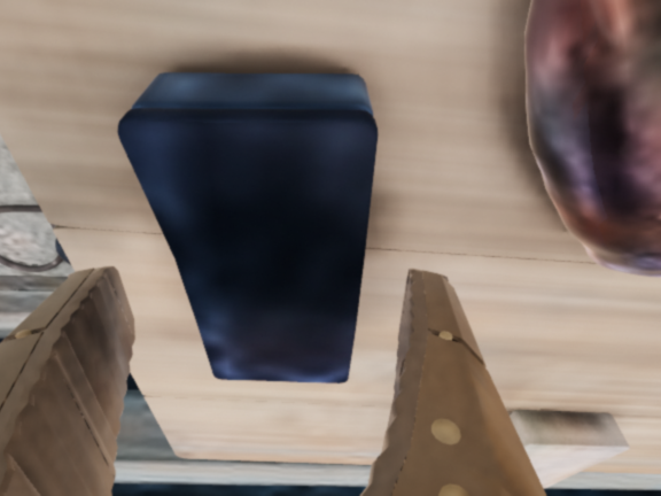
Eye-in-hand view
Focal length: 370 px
Comparing how far the surface at (287, 40) and the surface at (156, 278) are from the camera, the nearer is the surface at (287, 40).
From the viewpoint of this photo, the dark blue block at (254, 145) is 0.081 m away.
The estimated depth of the surface at (658, 381) from the camera is 0.241 m.
